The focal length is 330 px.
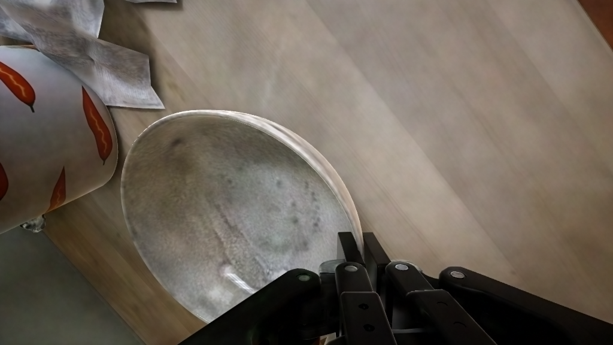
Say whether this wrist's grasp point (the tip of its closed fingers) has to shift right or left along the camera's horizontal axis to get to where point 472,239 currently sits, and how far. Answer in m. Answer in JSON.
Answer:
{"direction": "right", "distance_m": 0.079}

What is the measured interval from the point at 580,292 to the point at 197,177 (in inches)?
9.51

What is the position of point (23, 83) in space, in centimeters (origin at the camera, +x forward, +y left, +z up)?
(23.1, 20.1, 6.3)

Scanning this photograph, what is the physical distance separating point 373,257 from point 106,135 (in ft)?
0.828

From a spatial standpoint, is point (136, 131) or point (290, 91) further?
point (136, 131)

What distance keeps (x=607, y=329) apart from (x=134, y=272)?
1.310 feet

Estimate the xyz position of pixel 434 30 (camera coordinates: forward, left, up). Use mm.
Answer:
(168, -66, 73)

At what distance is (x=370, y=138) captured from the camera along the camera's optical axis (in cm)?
20.4

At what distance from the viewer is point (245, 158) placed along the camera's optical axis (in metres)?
0.199

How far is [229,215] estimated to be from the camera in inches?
8.78

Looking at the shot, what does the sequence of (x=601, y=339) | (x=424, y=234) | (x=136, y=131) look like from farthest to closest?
1. (x=136, y=131)
2. (x=424, y=234)
3. (x=601, y=339)

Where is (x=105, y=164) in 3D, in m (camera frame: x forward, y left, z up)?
(0.288, 0.177, 0.007)

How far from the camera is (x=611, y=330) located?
0.089m

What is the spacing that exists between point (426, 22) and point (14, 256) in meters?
0.502

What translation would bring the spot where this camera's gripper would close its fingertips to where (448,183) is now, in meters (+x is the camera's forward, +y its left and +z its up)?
(0.027, -0.061, 0.034)

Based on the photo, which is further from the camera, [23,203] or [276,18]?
[23,203]

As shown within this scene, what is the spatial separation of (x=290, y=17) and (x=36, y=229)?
0.377 meters

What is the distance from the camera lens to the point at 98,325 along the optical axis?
0.415 m

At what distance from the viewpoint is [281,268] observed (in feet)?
0.711

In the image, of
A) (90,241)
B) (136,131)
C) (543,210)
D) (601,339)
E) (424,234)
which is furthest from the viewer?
(90,241)

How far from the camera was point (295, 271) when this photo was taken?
0.121 metres

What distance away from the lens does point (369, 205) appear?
223 mm

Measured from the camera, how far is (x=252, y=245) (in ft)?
0.736

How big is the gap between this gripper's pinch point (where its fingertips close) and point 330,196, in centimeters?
3.1

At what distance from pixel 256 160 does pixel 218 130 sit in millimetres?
30

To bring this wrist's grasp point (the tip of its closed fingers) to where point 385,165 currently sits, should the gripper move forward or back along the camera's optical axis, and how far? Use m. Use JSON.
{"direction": "forward", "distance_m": 0.038}

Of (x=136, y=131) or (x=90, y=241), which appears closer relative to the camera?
(x=136, y=131)
